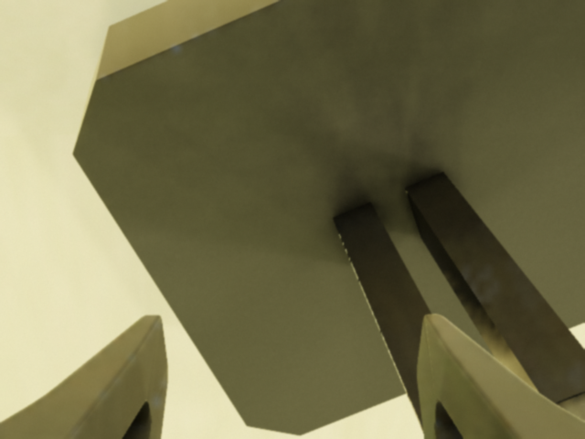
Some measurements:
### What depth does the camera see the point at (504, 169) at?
80.8 cm

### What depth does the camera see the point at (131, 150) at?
71.4 cm

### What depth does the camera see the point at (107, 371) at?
8.7 cm

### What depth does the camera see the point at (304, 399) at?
95.5 cm

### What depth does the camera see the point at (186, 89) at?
68.9 cm

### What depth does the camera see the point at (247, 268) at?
81.9 cm

